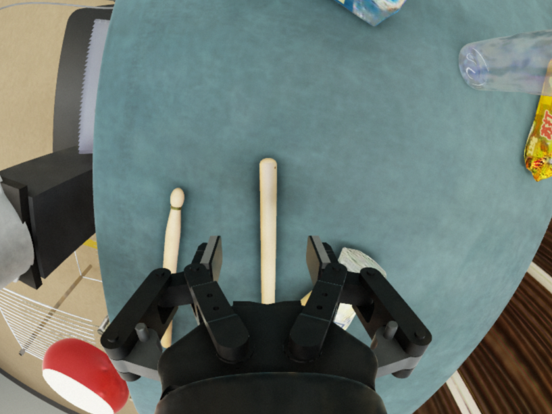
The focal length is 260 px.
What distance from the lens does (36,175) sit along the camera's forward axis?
0.291 meters

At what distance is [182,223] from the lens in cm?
26.0

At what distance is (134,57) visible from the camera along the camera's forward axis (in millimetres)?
196

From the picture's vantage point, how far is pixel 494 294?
33.6cm

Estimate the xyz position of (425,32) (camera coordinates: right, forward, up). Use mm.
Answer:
(157, 199, 179)

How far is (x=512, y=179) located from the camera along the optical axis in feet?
0.855

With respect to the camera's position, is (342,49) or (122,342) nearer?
(122,342)

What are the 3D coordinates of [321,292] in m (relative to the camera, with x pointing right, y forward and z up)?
(0.020, 0.111, -0.037)

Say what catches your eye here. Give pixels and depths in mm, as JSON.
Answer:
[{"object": "yellow cracker pack", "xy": [550, 151], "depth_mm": 199}, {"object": "drumstick", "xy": [267, 166], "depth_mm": 227}, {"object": "clear plastic bottle", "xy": [515, 65], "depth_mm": 132}]

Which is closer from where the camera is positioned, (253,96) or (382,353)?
(382,353)

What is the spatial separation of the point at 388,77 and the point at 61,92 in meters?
1.015

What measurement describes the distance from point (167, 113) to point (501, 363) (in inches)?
40.17

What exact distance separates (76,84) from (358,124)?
937mm

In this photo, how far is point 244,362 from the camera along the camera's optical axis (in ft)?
0.265

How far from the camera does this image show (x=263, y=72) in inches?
8.36

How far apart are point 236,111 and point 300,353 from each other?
0.203 metres

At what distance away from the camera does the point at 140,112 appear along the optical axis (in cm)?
21.7

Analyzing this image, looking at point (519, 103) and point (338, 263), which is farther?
point (519, 103)
